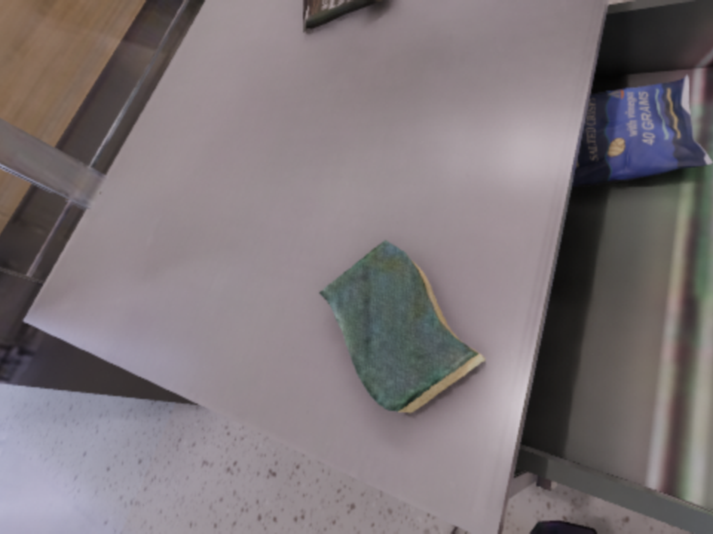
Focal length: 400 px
<question>In this picture, how far from the camera is point [346, 399] (inches)?</question>
<answer>11.6 in</answer>
<question>If you measured from the camera, how much farther would point [125, 162] be than point [504, 276] (inches)?</question>
<answer>13.4 in</answer>
<question>Estimate depth: point [594, 15]. In inches, please.</question>
<answer>12.4 in</answer>
<question>If I drew a straight line from point [681, 521] to point [346, 399], how long would it be (inches)?</question>
<answer>10.4 in</answer>
